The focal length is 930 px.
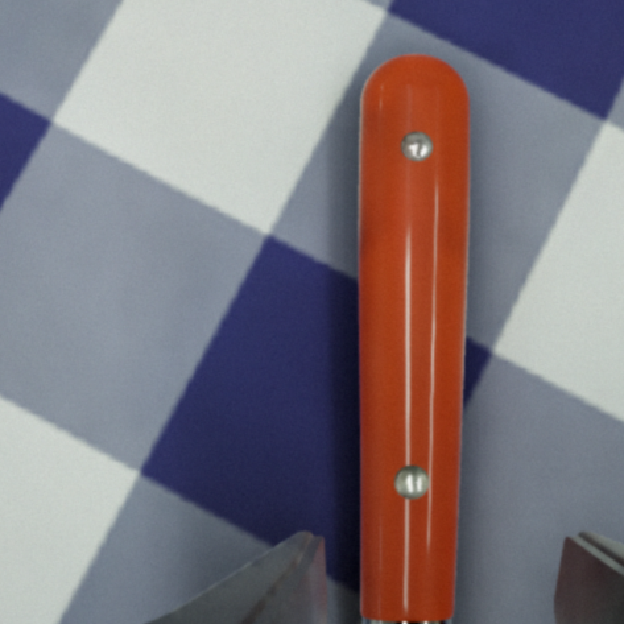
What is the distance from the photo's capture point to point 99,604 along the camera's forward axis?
148 mm

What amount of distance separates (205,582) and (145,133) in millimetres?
74

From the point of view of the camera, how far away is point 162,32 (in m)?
0.16

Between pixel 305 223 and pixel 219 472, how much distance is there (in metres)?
0.04

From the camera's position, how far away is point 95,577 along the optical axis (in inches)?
5.84

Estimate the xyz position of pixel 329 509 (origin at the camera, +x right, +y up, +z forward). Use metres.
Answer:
(0.003, -0.031, 0.147)

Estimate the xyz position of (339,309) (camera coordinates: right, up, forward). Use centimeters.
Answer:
(0.5, 0.0, 15.2)

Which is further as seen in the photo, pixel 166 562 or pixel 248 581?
pixel 166 562

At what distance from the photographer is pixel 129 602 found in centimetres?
14.7

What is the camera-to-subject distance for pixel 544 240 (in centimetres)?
15.1

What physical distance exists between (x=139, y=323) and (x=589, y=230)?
7.5cm

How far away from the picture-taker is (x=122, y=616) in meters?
0.15

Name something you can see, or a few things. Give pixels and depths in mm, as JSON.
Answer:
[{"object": "spoon", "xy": [430, 153], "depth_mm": 140}]

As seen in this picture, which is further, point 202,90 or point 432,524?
point 202,90

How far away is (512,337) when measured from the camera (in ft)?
0.49

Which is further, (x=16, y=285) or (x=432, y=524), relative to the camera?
(x=16, y=285)

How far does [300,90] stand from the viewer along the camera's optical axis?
158 millimetres

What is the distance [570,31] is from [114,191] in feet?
0.27
